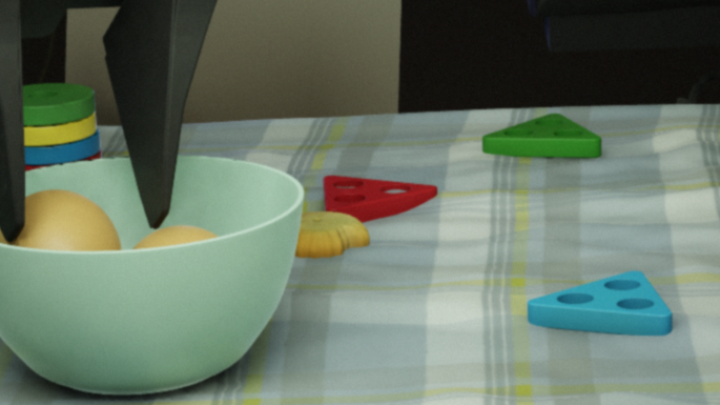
Less than 2 m between the lens and point <469, 326>? Yes or no?
Yes
Less than 1.3 m between the lens and the blue triangle @ <581, 308>? Yes or no?
Yes
Less than 0.7 m between the lens and the yellow disc @ <75, 134>? Yes or no?
No
Less than 2 m between the lens and the green triangle @ <559, 141>? Yes or no?
Yes
Less than 2 m between the lens and point <588, 156>? Yes or no?
Yes
Less than 2 m between the lens and the round cookie @ <330, 229>? Yes or no?
Yes
depth from camera for the red triangle @ <346, 200>
Use metres.
~1.030 m
From this vantage point, how far off is point <5, 135> (metres)?
~0.820 m
